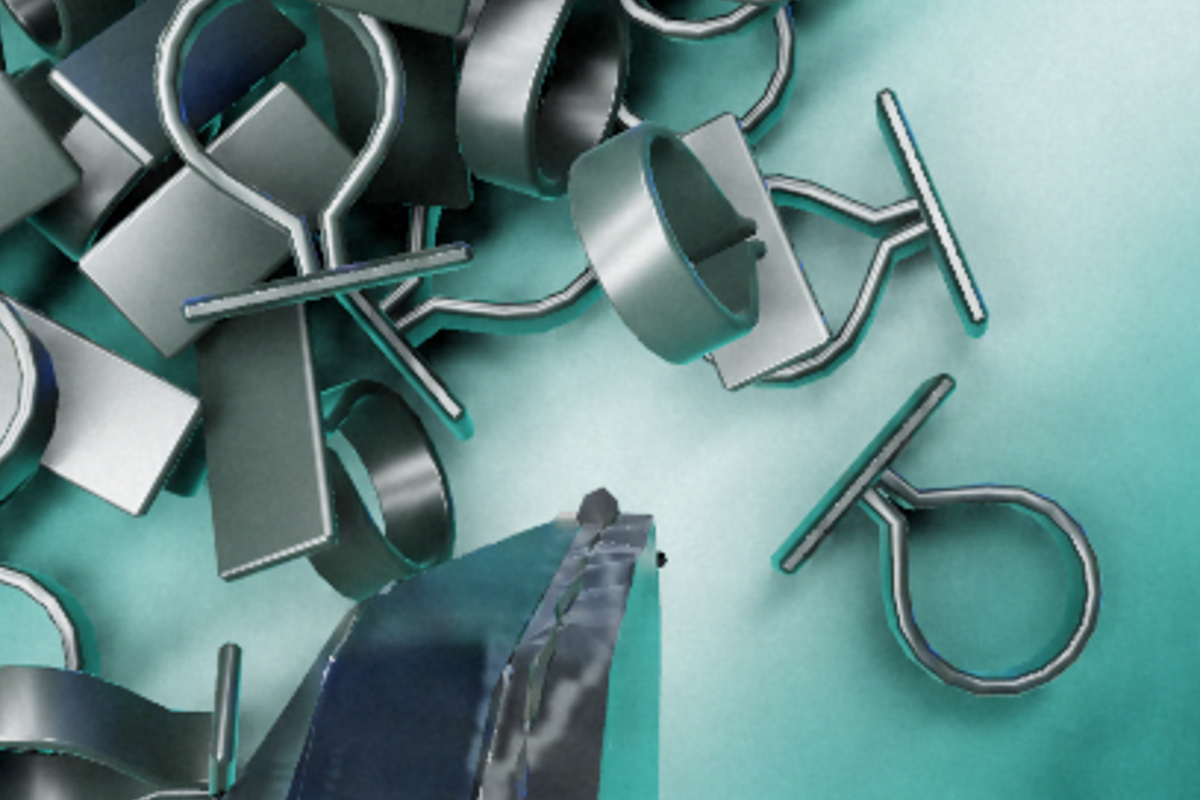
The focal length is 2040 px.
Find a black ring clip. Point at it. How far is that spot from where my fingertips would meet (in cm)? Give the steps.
Where the fingertips would meet: at (919, 566), depth ≈ 10.5 cm
Black ring clip: at (863, 475), depth ≈ 11.7 cm
Ahead = object depth - fingertip depth = 11.7 - 10.5 = 1.2 cm
Right of the fingertips ≈ -0.2 cm
Down from the fingertips ≈ -0.5 cm
Distance = √(ahead² + right² + down²) = √(1.2² + (-0.2)² + (-0.5)²) = 1.3 cm
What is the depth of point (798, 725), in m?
0.124
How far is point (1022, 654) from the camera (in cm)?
12.4
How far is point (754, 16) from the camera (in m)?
0.116
